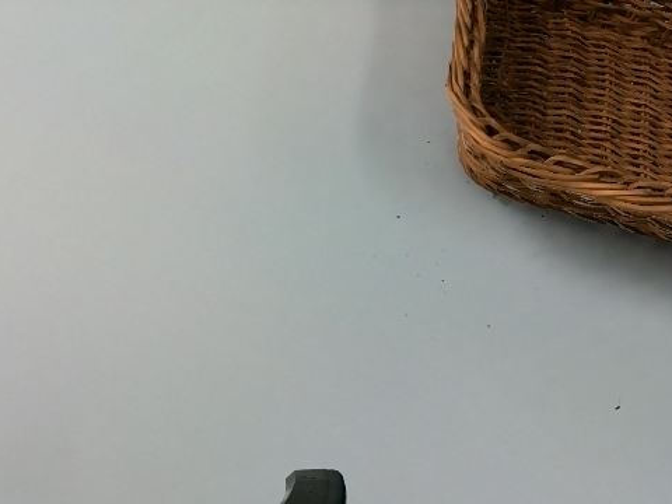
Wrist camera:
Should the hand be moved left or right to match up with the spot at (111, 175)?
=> left
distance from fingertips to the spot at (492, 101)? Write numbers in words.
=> forty-one centimetres
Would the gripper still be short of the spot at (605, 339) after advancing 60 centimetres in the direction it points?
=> no
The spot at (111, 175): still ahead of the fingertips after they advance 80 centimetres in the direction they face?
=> no
